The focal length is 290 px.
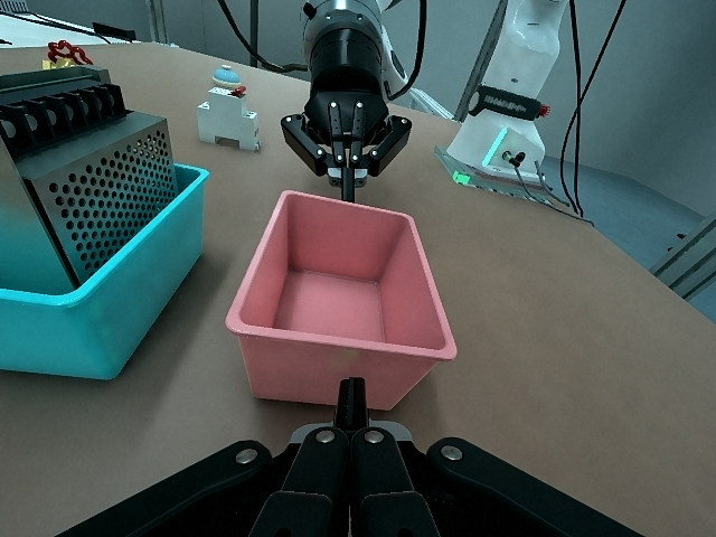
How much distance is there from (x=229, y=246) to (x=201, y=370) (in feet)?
0.429

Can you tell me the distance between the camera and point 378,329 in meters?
0.237

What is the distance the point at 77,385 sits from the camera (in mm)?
160

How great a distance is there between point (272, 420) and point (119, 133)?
6.91 inches

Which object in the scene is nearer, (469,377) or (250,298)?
(250,298)

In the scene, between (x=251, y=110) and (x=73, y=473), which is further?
(x=251, y=110)

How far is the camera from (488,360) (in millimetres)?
241

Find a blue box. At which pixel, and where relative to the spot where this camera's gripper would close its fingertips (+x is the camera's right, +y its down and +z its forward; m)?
(67,340), offset (-0.133, -0.021, 0.015)

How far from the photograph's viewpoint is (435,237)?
38.8 centimetres

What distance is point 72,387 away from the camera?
15.9 centimetres

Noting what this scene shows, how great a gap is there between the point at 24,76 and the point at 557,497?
0.798 ft

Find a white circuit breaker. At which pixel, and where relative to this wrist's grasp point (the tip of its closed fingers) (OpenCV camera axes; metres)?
(233, 121), offset (-0.186, -0.276, 0.320)

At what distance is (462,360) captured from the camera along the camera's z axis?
9.25 inches

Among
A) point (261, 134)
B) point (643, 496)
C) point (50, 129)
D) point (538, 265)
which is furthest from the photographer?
point (261, 134)

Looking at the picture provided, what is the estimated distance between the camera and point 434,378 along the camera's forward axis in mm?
217

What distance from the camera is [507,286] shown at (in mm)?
334

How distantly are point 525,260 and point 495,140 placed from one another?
1.014 ft

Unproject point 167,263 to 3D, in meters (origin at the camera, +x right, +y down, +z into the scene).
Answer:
(-0.127, -0.003, 0.195)

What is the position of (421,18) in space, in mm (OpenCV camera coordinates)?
(44, -174, 203)

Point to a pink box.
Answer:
[333,273]
